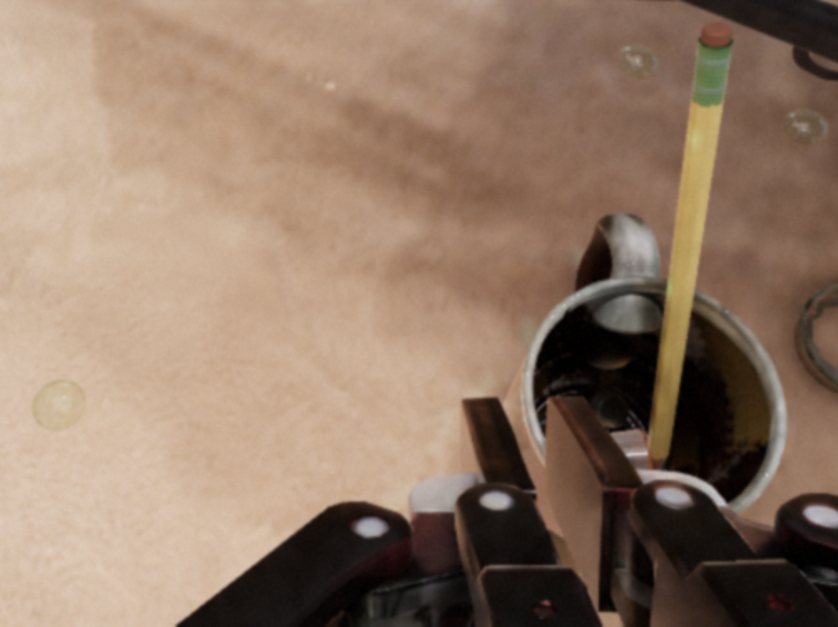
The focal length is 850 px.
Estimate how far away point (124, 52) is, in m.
0.409
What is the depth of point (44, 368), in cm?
34.0
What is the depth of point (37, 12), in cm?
42.4
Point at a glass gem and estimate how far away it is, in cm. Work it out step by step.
Position in the image: (69, 398)
Opposite edges: (33, 404), (84, 404)
Size in the image = 84 - 33 = 51 px
Physical size ≈ 1.9 cm
Depth = focal length × physical size / size in the image = 850 × 1.9 / 51 = 31.7 cm
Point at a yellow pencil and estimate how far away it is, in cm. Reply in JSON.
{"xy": [666, 397], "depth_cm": 27.5}
